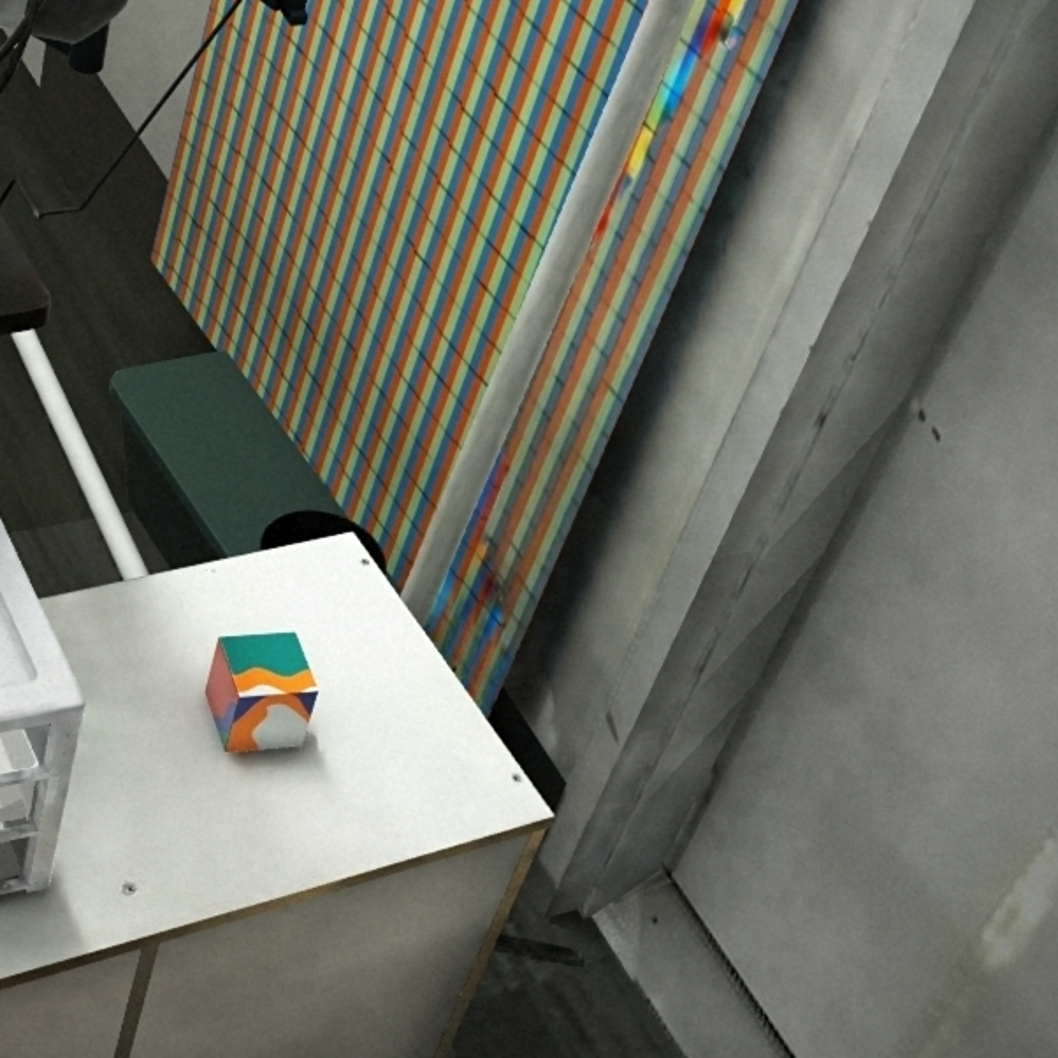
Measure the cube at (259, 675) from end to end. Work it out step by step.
Physical size ≈ 7.8 cm
Edge pixels: (256, 634), (265, 748)
Apparent size = √((265 - 256)² + (748 - 634)²) = 114 px
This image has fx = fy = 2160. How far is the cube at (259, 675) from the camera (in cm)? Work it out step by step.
Distance = focal length × physical size / apparent size = 2160 × 7.8 / 114 = 147.8 cm
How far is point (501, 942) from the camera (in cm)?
245.7
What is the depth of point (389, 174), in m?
2.46
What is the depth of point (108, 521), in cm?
281.4
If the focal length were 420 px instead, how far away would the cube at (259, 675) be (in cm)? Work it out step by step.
Distance = focal length × physical size / apparent size = 420 × 7.8 / 114 = 28.7 cm
